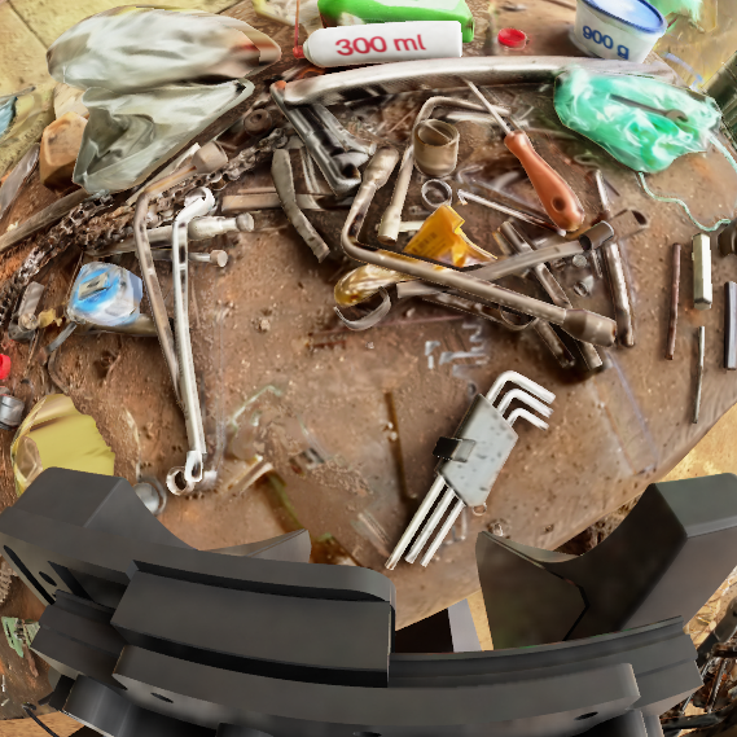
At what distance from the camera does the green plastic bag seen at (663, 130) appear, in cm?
29.6 centimetres.
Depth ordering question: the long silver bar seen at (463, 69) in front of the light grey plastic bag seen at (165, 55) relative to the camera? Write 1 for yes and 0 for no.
0
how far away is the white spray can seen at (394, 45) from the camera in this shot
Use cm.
33.8 centimetres.
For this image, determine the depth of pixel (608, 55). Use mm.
350 millimetres.
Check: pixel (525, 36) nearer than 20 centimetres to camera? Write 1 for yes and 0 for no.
0
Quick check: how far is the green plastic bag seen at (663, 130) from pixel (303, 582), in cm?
48.4 centimetres.
